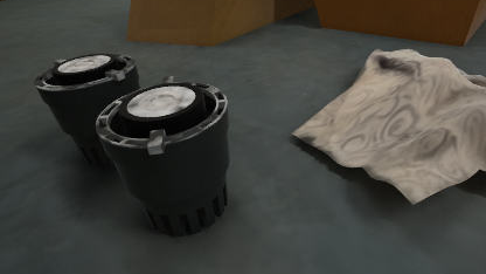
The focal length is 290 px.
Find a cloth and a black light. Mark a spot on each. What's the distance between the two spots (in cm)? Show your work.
Cloth: at (417, 128), depth ≈ 20.6 cm
Black light: at (188, 164), depth ≈ 12.9 cm
Offset in the image plane ≈ 14.8 cm
Depth offset = 20.6 - 12.9 = 7.7 cm
Total distance = sqrt(offset in the image plane^2 + depth offset^2) = sqrt(14.8^2 + 7.7^2) = 16.7 cm
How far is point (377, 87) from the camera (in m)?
0.25
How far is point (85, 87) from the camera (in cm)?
17.6
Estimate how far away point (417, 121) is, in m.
0.21
